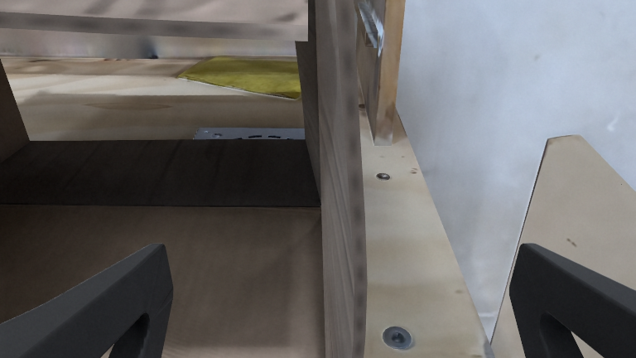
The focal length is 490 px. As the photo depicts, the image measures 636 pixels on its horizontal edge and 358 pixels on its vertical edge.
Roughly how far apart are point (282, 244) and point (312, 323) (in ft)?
0.26

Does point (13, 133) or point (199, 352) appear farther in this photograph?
point (13, 133)

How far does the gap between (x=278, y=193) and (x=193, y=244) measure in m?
0.09

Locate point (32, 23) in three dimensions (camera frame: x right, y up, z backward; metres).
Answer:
(-0.047, 0.026, -0.081)

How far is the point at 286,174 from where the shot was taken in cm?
44.0

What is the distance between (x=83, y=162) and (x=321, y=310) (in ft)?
0.93

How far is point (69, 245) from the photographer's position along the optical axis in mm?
359

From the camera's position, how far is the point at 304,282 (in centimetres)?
32.6

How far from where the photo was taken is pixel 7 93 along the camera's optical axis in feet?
1.50

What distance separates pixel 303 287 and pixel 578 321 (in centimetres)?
25.1

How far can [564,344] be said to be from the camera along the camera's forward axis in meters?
0.09

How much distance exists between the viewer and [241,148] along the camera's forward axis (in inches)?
18.60

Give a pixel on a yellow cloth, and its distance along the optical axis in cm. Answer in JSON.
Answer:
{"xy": [248, 74], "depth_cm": 67.9}

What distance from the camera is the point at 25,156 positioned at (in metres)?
0.47

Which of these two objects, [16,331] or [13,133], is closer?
[16,331]

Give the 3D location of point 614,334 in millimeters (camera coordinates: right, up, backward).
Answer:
(43, -23, -72)

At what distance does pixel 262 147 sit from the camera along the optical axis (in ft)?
1.55
